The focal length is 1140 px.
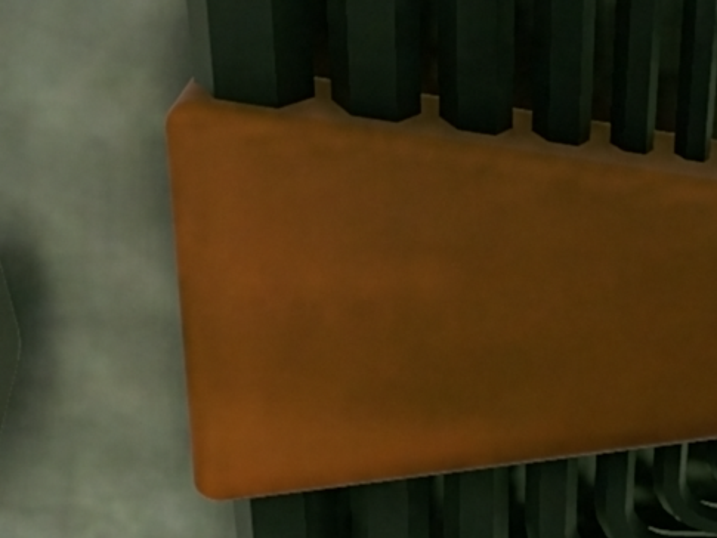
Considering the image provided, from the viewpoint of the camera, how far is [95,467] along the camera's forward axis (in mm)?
105

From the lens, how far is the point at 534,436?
8.6cm

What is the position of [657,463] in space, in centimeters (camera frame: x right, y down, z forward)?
(2.4, 1.6, 9.3)

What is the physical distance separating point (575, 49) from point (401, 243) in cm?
1.8

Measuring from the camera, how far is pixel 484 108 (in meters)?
0.079

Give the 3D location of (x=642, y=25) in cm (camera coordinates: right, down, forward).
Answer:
(2.0, -1.7, 7.6)

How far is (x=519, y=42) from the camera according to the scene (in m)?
0.085

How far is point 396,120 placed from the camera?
0.260 feet

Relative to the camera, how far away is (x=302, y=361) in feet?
0.278

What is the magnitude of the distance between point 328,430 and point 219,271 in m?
0.015

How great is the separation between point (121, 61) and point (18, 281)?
0.022 metres

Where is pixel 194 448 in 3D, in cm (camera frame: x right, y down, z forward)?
(-1.2, 1.3, 8.9)

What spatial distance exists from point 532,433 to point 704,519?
0.064 feet

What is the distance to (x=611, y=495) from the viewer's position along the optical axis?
0.308 feet

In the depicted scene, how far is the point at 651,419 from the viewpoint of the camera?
0.085 m

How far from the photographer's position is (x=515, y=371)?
0.275 ft
